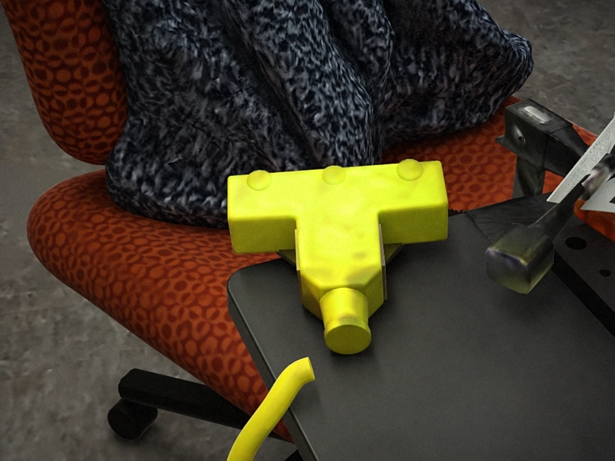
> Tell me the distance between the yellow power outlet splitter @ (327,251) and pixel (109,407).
approx. 42.4 inches
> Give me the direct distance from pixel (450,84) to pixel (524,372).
approx. 25.0 inches
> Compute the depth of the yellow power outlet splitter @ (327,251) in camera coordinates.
approx. 20.4 inches
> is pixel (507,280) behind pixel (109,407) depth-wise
no
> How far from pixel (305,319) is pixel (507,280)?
approx. 3.8 inches
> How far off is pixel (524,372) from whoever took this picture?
approx. 19.6 inches
